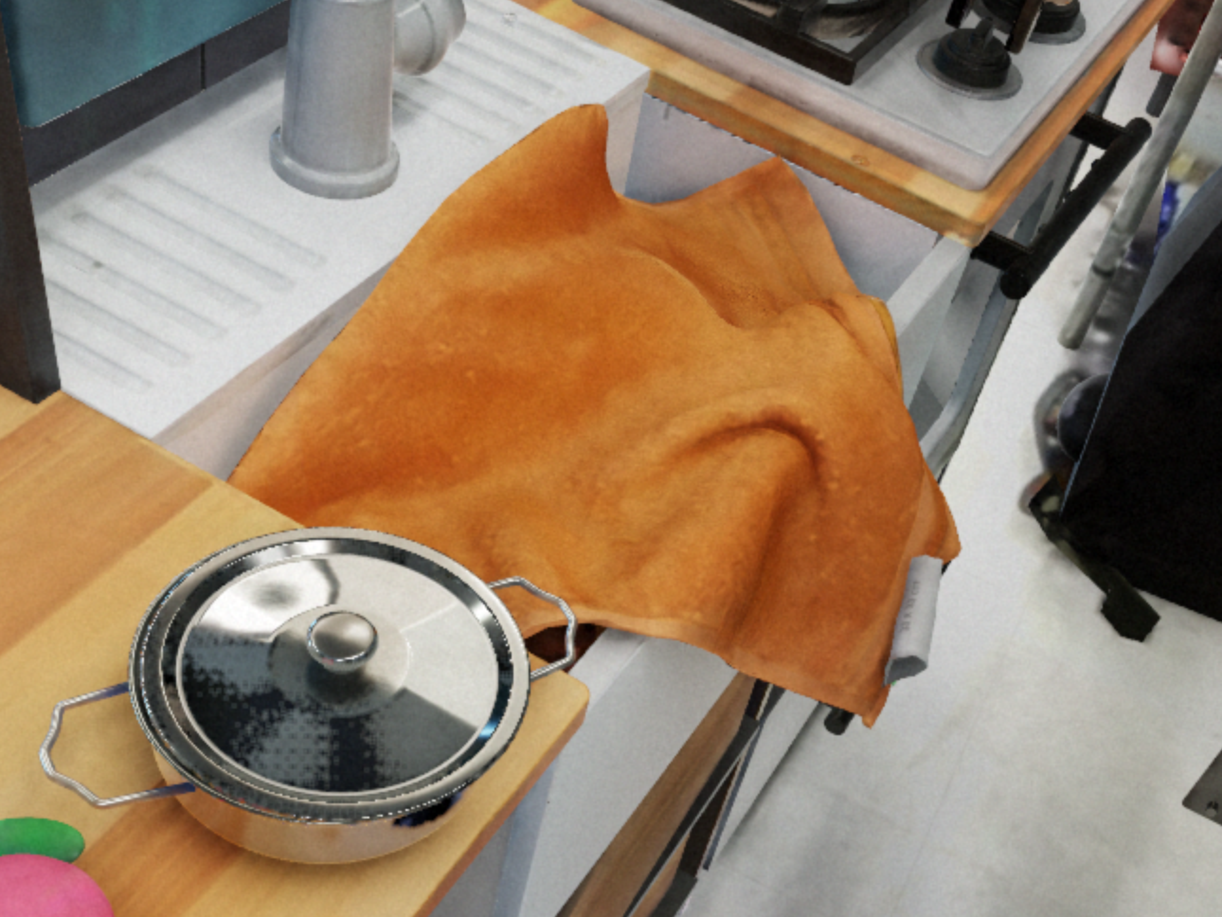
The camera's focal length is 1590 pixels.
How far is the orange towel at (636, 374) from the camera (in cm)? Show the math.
Real span ≈ 21.4 cm
Endpoints: (379, 282), (937, 482)
Span in the image = sqrt((937 - 379)^2 + (482 - 282)^2) = 593 px
Depth = focal length * real span / span in the image = 1590 * 21.4 / 593 = 57.4 cm
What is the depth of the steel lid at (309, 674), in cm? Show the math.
Real span ≈ 9.8 cm
Endpoints: (140, 674), (530, 674)
Span in the image = 530 - 140 = 390 px
Depth = focal length * real span / span in the image = 1590 * 9.8 / 390 = 40.0 cm
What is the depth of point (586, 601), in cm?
50.1
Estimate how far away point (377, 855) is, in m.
0.405
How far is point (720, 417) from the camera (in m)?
0.570
